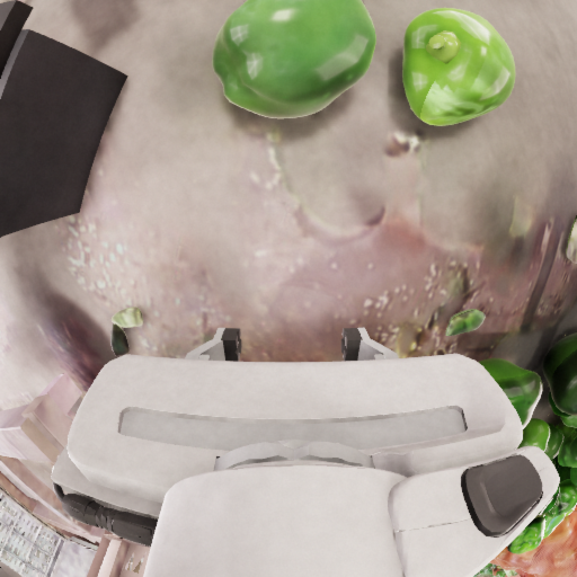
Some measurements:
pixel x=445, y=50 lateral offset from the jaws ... Right by 0.103 m.
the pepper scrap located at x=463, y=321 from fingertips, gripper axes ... Right by 0.179 m; down by 0.029 m; forward by 0.060 m.
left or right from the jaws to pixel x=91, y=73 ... Left.
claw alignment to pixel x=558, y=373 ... Right by 0.365 m; down by 0.102 m.
